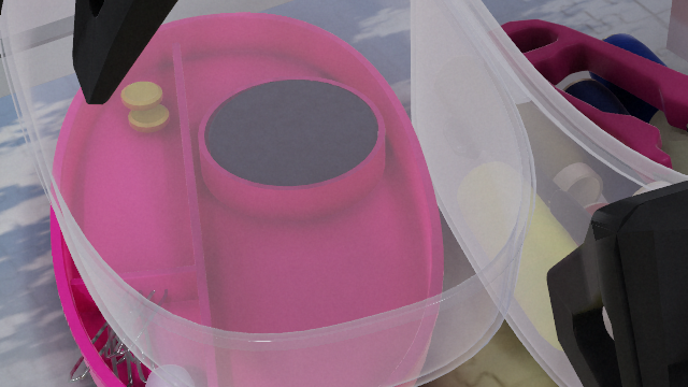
Input: Checking: how far is the surface at [15, 315] from my camera right now in cm?
Output: Approximately 34.1 cm.
Input: What's the depth to the surface at [526, 384] in cm?
Output: Approximately 32.2 cm.
Input: In this picture, how far from the camera is the surface at [612, 270] in cm?
Output: Approximately 21.9 cm.
Input: Say which is more distant from the camera: the surface at [16, 134] or the surface at [632, 205].
Output: The surface at [16, 134].
Input: What's the range from the camera to the surface at [632, 356] in cm?
Output: Approximately 22.0 cm.
Input: How much distance separates the camera from the surface at [581, 102] in cm?
Output: Approximately 35.4 cm.
